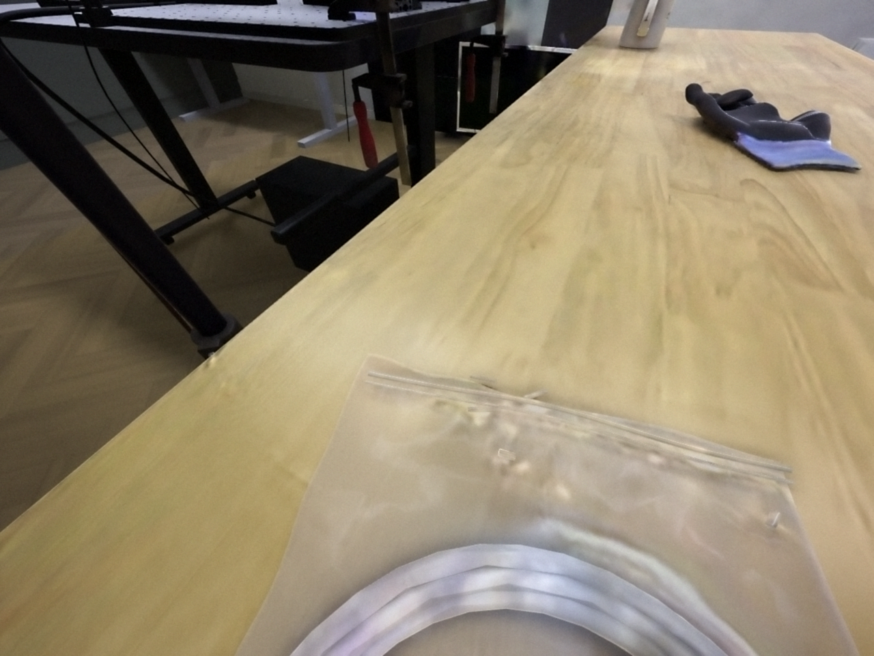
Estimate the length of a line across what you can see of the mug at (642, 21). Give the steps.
Physical size ≈ 8.2 cm
Edges: (627, 16), (664, 29)
Size in the image = √((664 - 627)² + (29 - 16)²) = 39 px
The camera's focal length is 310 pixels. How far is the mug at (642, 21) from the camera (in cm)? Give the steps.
Depth = focal length · physical size / size in the image = 310 · 8.2 / 39 = 65.2 cm
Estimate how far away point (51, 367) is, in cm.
95.2
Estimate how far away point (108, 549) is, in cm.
9.5
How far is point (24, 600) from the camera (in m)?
0.088
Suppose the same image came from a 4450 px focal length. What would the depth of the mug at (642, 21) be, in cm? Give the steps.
Depth = focal length · physical size / size in the image = 4450 · 8.2 / 39 = 935.6 cm
